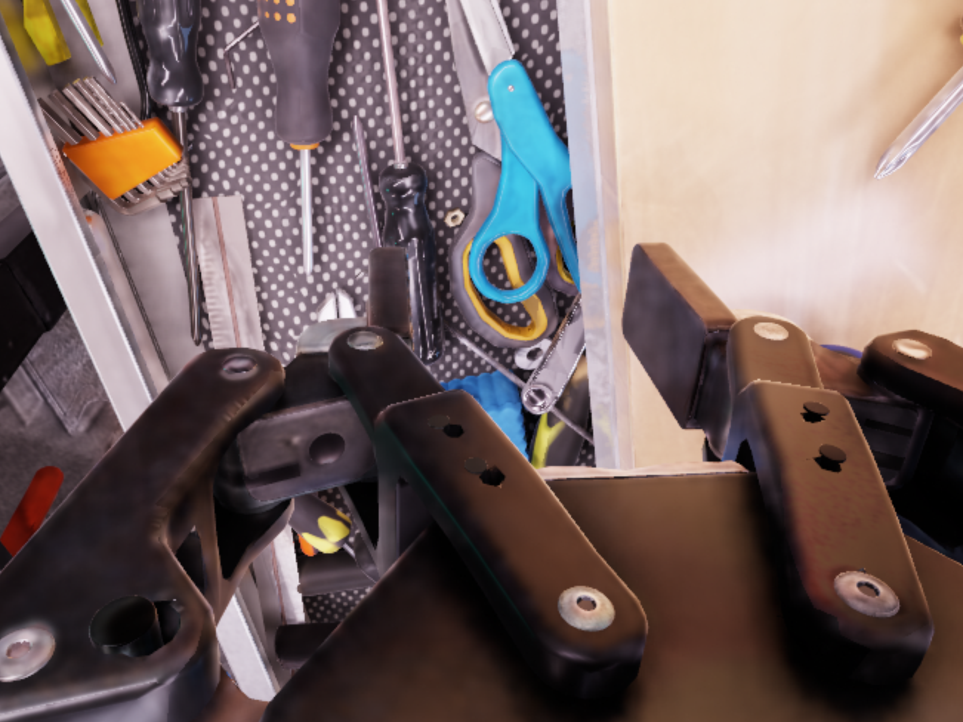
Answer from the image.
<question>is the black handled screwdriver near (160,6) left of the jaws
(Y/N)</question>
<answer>Y</answer>
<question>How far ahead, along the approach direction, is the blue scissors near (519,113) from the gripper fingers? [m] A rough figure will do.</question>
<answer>0.17 m</answer>
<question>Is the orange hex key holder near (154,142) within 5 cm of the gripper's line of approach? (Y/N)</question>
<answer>N</answer>
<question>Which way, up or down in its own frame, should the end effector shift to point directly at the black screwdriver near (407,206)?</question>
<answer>down</answer>
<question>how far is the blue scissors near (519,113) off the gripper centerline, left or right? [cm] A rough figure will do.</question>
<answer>3 cm right</answer>
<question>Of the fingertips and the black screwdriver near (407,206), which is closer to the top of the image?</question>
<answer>the black screwdriver near (407,206)</answer>
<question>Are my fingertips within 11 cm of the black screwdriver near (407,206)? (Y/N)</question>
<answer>N</answer>
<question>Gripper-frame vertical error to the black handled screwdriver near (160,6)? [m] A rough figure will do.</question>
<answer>0.04 m up</answer>
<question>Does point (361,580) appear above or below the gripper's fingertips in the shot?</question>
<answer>below</answer>
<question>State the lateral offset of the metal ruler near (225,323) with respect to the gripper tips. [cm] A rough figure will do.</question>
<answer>10 cm left</answer>
